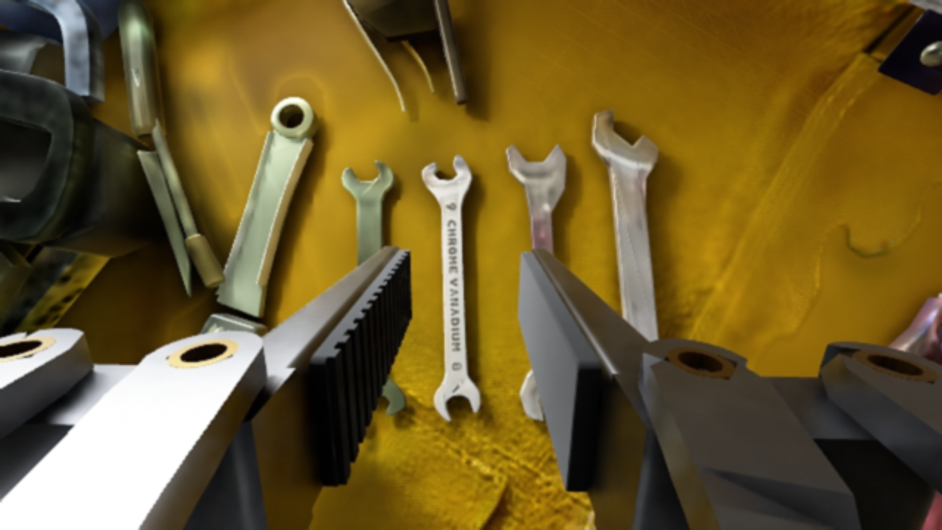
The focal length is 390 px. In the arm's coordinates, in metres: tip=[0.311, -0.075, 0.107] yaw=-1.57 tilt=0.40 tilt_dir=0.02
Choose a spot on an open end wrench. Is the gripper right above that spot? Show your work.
Open end wrench: at (546, 193)
Where the gripper would land: (469, 297)
Error right in the image ≈ 0.035 m
Error up in the image ≈ 0.048 m
Image right, in the arm's axes = (cos(yaw), sin(yaw)) = (cos(-1.57), sin(-1.57)) = (0.001, -1.000)
Image up, in the arm's axes = (-sin(yaw), cos(yaw)) = (1.000, 0.001)
Move = error right × image right + error up × image up = 0.035 × (0.001, -1.000) + 0.048 × (1.000, 0.001) = (0.048, -0.035) m
New position = tip + move = (0.311, -0.075) + (0.048, -0.035) = (0.359, -0.110) m
Distance to move = √(0.048² + (-0.035)²) = 0.059 m
Lined up (within 0.02 m)? 0.059 ≥ 0.02, so no
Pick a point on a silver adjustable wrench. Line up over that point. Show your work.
Silver adjustable wrench: at (273, 172)
Where the gripper would land: (469, 297)
Error right in the image ≈ -0.092 m
Error up in the image ≈ 0.056 m
Image right, in the arm's axes = (cos(yaw), sin(yaw)) = (cos(-1.57), sin(-1.57)) = (0.001, -1.000)
Image up, in the arm's axes = (-sin(yaw), cos(yaw)) = (1.000, 0.001)
Move = error right × image right + error up × image up = -0.092 × (0.001, -1.000) + 0.056 × (1.000, 0.001) = (0.056, 0.092) m
New position = tip + move = (0.311, -0.075) + (0.056, 0.092) = (0.367, 0.017) m
Distance to move = √(0.056² + 0.092²) = 0.108 m
Lined up to begin with (within 0.02 m)? 0.108 ≥ 0.02, so no
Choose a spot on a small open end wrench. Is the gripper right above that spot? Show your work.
Small open end wrench: at (368, 190)
Where the gripper would land: (469, 297)
Error right in the image ≈ -0.048 m
Error up in the image ≈ 0.049 m
Image right, in the arm's axes = (cos(yaw), sin(yaw)) = (cos(-1.57), sin(-1.57)) = (0.001, -1.000)
Image up, in the arm's axes = (-sin(yaw), cos(yaw)) = (1.000, 0.001)
Move = error right × image right + error up × image up = -0.048 × (0.001, -1.000) + 0.049 × (1.000, 0.001) = (0.049, 0.048) m
New position = tip + move = (0.311, -0.075) + (0.049, 0.048) = (0.360, -0.027) m
Distance to move = √(0.049² + 0.048²) = 0.069 m
Lined up (within 0.02 m)? 0.069 ≥ 0.02, so no
